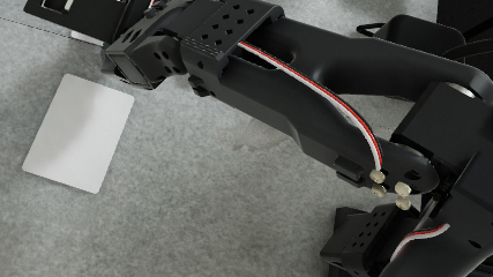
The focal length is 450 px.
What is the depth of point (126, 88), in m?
0.392
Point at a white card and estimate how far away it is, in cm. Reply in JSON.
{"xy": [75, 122], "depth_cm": 37.2}
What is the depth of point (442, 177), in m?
0.164
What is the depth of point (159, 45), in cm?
24.2
